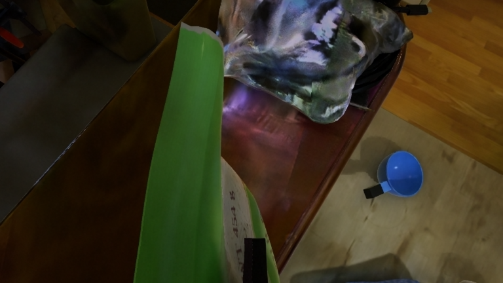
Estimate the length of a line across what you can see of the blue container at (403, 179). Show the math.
Physical size ≈ 5.9 cm
Edge pixels: (391, 153), (394, 195)
Size in pixels = √((394 - 391)² + (195 - 153)²) = 42 px
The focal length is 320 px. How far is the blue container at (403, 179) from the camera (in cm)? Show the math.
Distance from the camera = focal length · physical size / size in pixels = 320 · 5.9 / 42 = 45.0 cm
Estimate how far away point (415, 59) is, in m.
1.60
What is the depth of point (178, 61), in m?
0.09
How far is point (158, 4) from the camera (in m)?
1.73
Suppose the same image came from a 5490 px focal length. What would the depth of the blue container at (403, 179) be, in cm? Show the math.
Distance from the camera = focal length · physical size / size in pixels = 5490 · 5.9 / 42 = 771.2 cm
